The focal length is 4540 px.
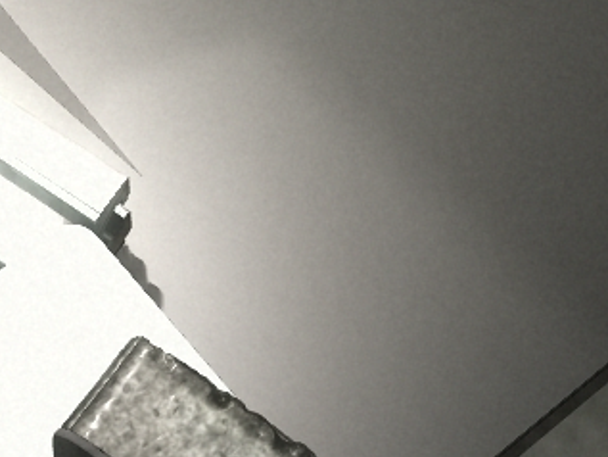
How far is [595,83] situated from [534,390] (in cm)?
8.7

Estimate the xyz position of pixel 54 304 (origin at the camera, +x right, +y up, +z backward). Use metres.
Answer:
(-0.061, -0.019, -1.113)

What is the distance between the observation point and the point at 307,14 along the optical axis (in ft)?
3.950

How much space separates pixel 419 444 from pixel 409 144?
82 millimetres

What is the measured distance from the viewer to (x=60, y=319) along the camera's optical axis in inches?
43.77

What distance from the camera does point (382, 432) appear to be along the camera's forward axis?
1.164 metres

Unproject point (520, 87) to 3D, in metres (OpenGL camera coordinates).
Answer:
(0.057, 0.037, -1.198)

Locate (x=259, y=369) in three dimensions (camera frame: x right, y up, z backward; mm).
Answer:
(-11, -36, -1170)

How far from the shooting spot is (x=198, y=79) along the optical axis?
3.927ft

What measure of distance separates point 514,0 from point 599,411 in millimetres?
750

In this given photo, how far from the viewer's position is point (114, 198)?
3.717 ft

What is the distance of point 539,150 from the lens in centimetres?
119.2

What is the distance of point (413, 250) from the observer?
1182 mm

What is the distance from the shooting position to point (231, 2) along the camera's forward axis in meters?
1.205

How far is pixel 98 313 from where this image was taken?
1.113 m
